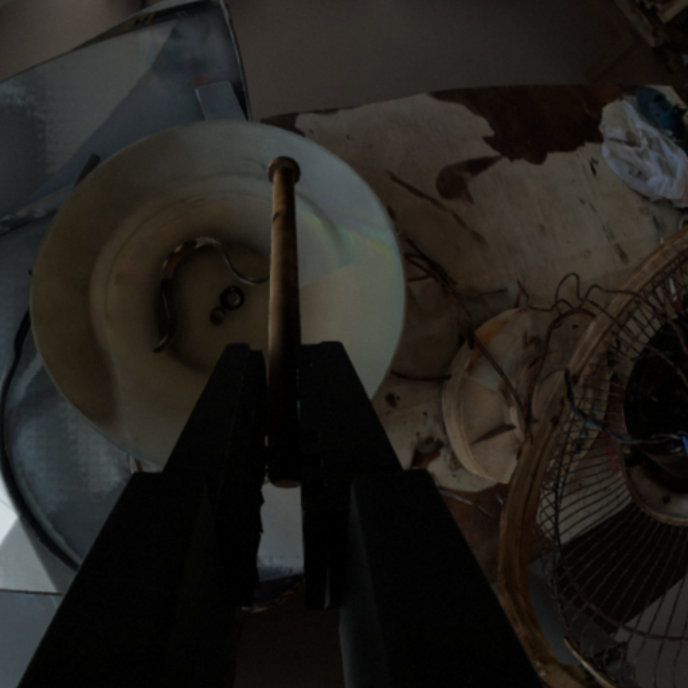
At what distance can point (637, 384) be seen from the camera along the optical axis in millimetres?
217

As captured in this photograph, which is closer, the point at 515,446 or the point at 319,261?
the point at 319,261

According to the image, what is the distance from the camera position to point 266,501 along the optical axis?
235 millimetres

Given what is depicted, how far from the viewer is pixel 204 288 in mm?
226

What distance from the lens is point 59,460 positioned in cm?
21.6

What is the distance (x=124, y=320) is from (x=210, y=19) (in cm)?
22.4

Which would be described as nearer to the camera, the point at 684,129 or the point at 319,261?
the point at 319,261

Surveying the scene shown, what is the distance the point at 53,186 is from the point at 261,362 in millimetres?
252

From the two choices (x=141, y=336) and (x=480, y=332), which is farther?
(x=480, y=332)

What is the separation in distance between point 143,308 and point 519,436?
366 mm

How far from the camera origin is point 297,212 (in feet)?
0.596

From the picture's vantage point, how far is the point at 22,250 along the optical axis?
0.690ft

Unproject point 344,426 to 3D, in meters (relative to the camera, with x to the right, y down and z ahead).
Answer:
(0.000, 0.009, 0.045)

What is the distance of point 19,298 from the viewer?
0.692 ft

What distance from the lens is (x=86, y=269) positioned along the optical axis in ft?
0.520

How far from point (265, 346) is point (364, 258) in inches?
3.39

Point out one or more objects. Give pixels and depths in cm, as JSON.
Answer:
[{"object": "white cloth rag", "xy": [664, 178], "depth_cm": 47.4}, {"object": "silver metal tray", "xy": [204, 74], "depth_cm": 22.2}, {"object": "long brown bolt", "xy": [284, 438], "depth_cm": 5.8}, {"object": "dark cable", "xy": [4, 383], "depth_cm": 19.5}]

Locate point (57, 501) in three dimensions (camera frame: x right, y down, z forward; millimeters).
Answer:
(-181, 110, 215)
